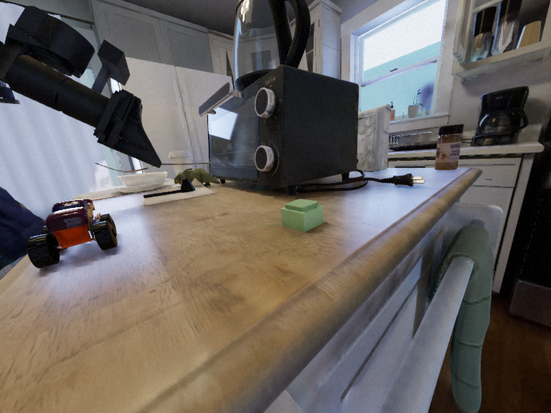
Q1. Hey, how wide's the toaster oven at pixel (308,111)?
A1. About 0.186 m

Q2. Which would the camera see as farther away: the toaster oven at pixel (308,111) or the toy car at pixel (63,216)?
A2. The toaster oven

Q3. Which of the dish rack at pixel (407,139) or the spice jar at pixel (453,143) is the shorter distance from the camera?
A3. The spice jar

